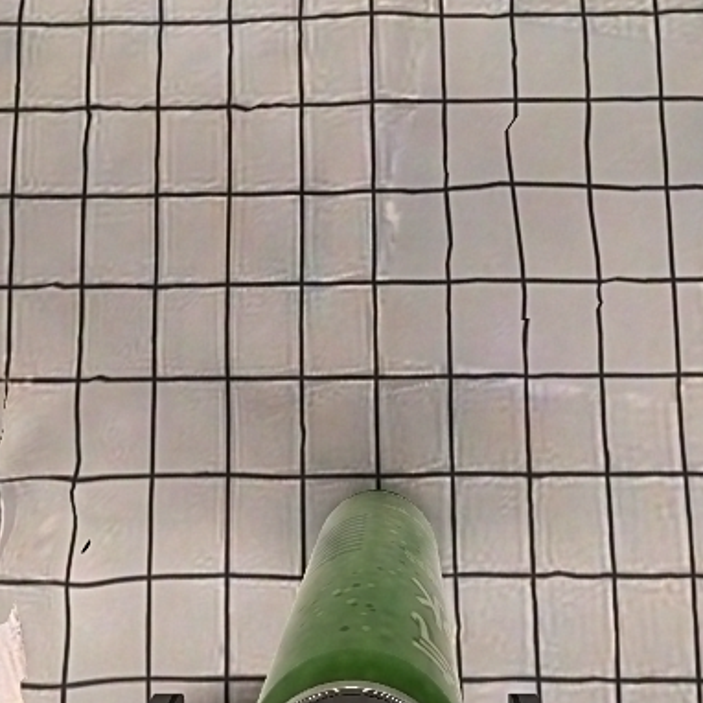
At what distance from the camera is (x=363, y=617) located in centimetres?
15.9

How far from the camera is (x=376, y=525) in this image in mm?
222

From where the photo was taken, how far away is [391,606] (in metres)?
0.17

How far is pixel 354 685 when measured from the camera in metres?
0.14

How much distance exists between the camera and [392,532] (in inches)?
8.57
